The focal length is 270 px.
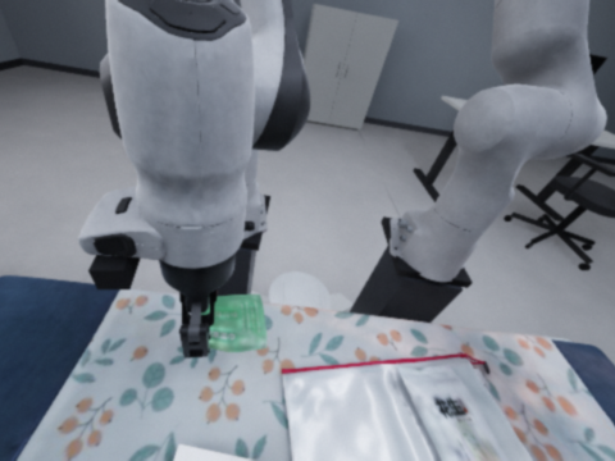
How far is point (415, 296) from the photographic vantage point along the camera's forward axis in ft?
2.249

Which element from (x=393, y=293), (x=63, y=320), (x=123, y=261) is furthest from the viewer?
(x=393, y=293)

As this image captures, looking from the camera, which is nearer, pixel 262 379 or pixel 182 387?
pixel 182 387

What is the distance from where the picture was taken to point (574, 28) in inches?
16.65

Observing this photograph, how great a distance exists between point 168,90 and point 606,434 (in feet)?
2.489

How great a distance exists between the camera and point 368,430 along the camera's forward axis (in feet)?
1.273

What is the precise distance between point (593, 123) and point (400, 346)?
46.8 centimetres

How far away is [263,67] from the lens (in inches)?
8.95

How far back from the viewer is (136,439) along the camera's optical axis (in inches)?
12.33

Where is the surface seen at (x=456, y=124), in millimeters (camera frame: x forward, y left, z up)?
(468, -238, 174)

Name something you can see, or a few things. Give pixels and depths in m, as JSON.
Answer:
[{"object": "white snack bag", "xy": [443, 401], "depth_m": 0.418}]

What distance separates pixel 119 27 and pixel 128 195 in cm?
13.9

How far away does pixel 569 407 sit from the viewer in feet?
1.646

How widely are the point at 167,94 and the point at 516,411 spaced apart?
64.3cm

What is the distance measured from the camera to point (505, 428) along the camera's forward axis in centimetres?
44.2

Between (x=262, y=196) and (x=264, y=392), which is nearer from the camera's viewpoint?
(x=264, y=392)

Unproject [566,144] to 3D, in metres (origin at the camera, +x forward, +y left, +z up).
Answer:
(0.471, -0.402, 0.136)

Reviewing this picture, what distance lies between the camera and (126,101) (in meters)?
0.133
